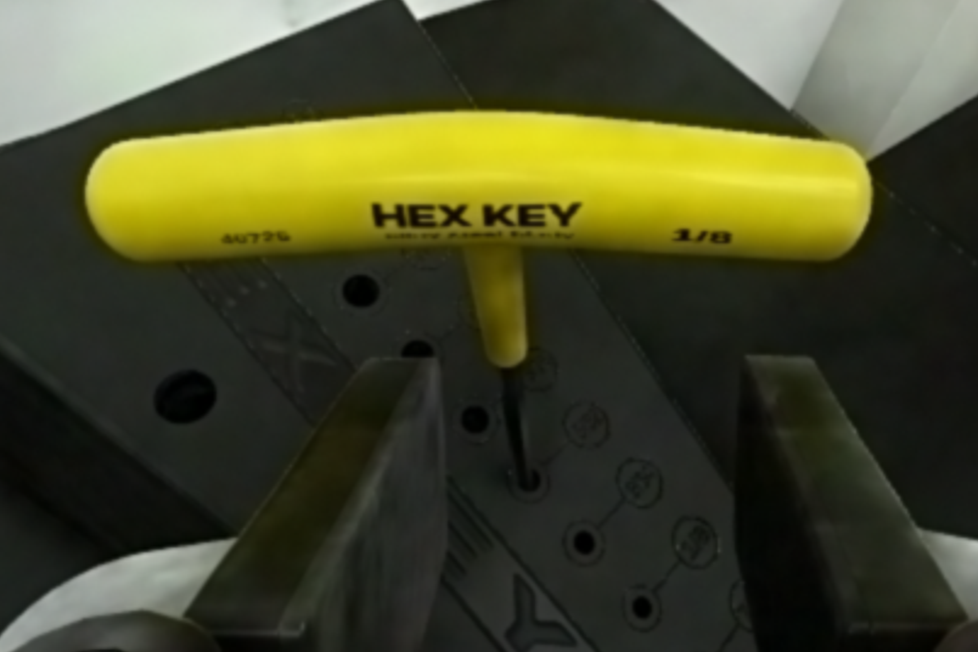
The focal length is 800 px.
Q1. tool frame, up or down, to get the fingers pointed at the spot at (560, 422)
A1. Down.

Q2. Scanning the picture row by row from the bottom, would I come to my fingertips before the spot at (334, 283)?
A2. Yes.

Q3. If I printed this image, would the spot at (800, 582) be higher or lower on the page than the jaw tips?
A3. Lower.

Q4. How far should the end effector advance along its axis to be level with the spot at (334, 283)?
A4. Approx. 8.6 centimeters.

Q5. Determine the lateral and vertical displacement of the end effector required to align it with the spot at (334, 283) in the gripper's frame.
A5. Left 5.4 centimeters, down 1.1 centimeters.

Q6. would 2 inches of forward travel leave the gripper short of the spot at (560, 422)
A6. Yes.

